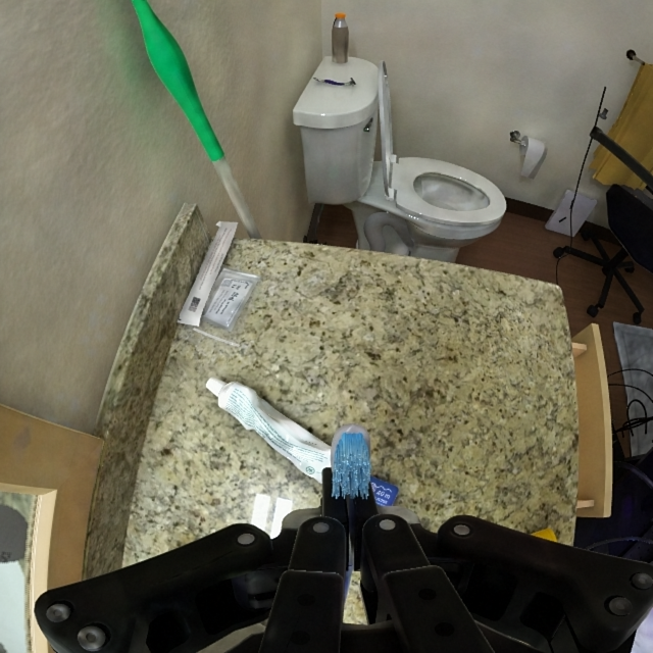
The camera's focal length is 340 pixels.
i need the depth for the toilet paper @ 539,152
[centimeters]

Close to 113.6 cm.

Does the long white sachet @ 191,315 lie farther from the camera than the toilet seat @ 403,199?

No.

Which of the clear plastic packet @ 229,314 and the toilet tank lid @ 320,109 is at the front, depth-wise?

The clear plastic packet is closest.

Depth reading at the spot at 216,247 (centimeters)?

Around 46.2 cm.

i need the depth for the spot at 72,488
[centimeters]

I'd estimate 22.0 cm.

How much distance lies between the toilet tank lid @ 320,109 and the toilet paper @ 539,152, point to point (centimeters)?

106.4 cm

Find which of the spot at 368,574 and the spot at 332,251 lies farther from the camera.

The spot at 332,251, by depth.

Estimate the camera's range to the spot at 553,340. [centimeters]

I'd say 39.8 cm.

